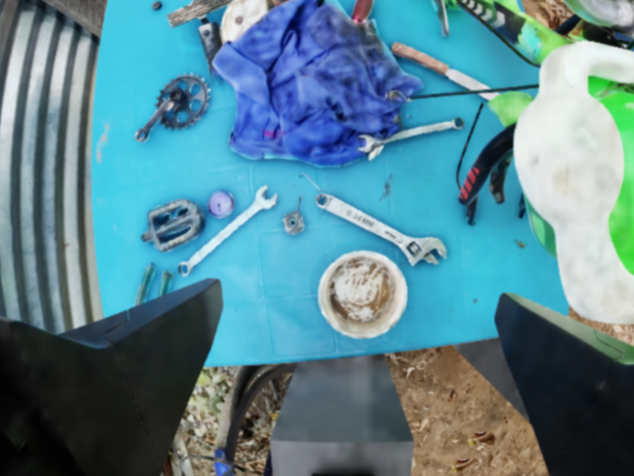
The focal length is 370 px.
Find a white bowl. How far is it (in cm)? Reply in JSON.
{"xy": [355, 304], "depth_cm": 49.9}
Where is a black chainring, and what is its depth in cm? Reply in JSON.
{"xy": [179, 101], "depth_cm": 45.9}
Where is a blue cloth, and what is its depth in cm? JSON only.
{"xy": [282, 94], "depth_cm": 44.1}
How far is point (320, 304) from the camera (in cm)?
45.2
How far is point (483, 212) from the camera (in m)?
0.497
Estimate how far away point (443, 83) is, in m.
0.483
